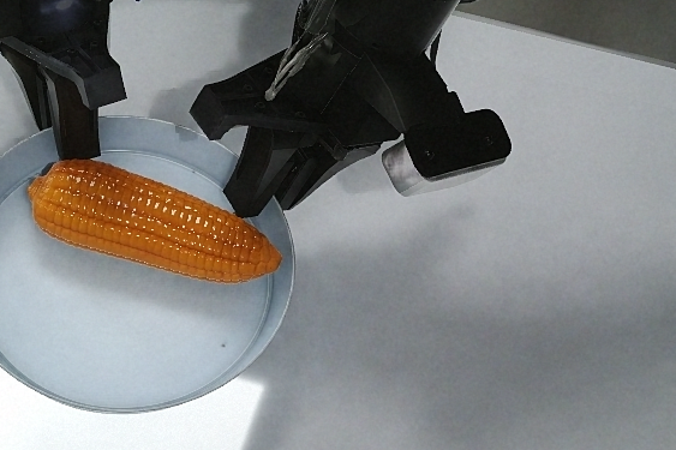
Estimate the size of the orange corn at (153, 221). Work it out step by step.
Physical size ≈ 13.7 cm
Endpoints: (27, 188), (282, 256)
Apparent size = √((282 - 27)² + (256 - 188)²) = 264 px
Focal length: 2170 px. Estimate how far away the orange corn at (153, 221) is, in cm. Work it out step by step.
Distance = focal length · physical size / apparent size = 2170 · 13.7 / 264 = 112.6 cm
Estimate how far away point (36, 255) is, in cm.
114.0
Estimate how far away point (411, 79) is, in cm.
106.0
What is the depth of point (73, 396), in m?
1.096
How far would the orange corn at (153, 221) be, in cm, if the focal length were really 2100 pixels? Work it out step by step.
Distance = focal length · physical size / apparent size = 2100 · 13.7 / 264 = 109.0 cm
